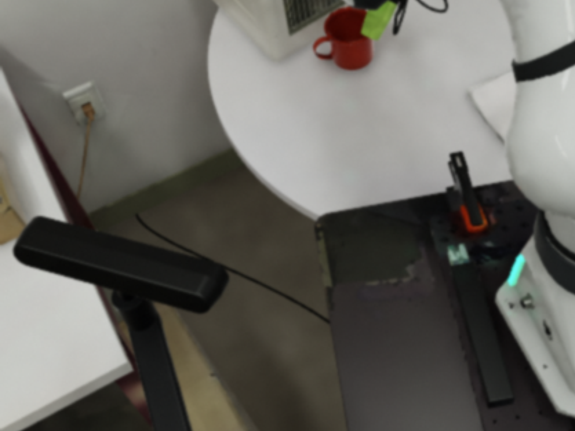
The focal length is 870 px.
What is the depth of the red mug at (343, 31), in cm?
156.6
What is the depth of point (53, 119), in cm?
192.6
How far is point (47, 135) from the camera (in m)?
1.953
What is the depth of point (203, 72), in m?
2.054
